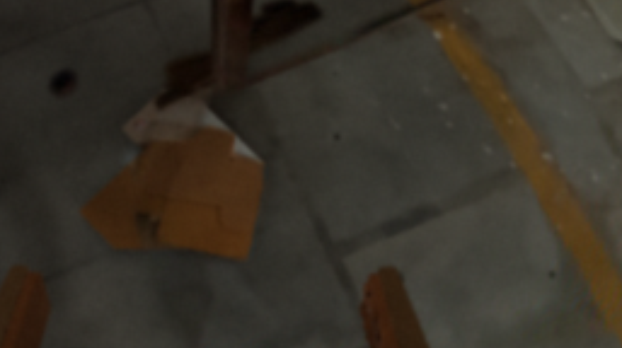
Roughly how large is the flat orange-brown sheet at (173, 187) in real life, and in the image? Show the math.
True size ~ 30.0 cm
Edges: (109, 182), (258, 194)
Apparent size = sqrt((258 - 109)**2 + (194 - 182)**2) = 149 px
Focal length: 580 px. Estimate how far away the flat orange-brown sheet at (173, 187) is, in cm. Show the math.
Distance from the camera = focal length * true size / apparent size = 580 * 30.0 / 149 = 116.8 cm
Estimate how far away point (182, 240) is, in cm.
110.4
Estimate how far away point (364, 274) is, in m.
1.092
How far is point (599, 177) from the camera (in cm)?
118.8
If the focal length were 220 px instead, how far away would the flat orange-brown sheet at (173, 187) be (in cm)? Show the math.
Distance from the camera = focal length * true size / apparent size = 220 * 30.0 / 149 = 44.3 cm
